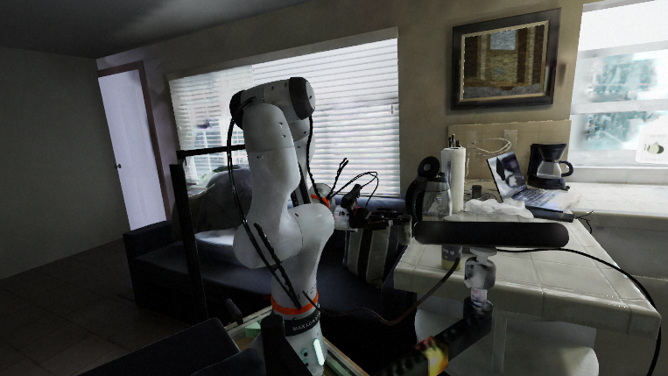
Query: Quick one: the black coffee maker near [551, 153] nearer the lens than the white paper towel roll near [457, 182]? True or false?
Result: false
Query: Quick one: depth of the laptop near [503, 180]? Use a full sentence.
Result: The scene depth at the laptop near [503, 180] is 1.47 m.
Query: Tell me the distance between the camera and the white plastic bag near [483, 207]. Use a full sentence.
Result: The camera sees the white plastic bag near [483, 207] at a depth of 1.30 m.
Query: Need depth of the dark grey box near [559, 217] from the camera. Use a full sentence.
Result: The dark grey box near [559, 217] appears at a camera distance of 1.18 m.
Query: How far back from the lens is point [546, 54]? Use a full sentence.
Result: The camera's distance to point [546, 54] comes out to 1.68 m.
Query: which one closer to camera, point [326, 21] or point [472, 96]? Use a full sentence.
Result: In this photo, of point [326, 21] and point [472, 96], the one closer to the camera is point [472, 96].
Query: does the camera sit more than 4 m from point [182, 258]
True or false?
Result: false
